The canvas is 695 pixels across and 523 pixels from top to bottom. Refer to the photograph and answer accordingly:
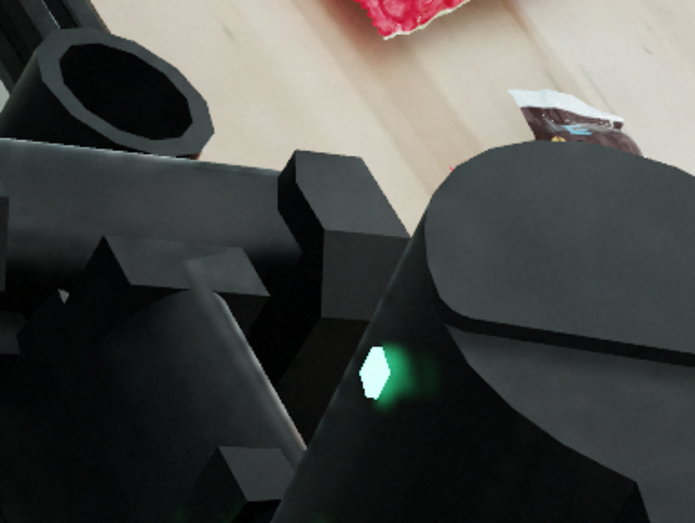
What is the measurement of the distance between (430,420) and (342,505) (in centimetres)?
2.1

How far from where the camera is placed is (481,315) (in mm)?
365

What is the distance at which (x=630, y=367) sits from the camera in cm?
37.1

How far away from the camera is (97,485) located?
1.522 feet

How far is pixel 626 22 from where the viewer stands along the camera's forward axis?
95.6 centimetres

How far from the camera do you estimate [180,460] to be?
1.492ft

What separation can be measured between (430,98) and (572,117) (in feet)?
0.151

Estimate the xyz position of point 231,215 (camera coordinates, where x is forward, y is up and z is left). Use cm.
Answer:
(51.5, 0.7, 1.8)

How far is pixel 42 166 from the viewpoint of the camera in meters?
0.500

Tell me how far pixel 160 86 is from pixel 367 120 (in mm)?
327

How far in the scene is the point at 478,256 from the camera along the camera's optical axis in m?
0.373

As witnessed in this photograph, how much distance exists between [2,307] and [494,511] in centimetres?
13.9

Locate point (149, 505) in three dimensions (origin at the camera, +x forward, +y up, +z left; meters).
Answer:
(0.456, -0.033, 0.027)

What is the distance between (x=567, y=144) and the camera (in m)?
0.397

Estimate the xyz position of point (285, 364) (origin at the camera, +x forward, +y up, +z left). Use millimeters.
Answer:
(500, -15, 9)

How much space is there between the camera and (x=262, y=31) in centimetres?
88.9
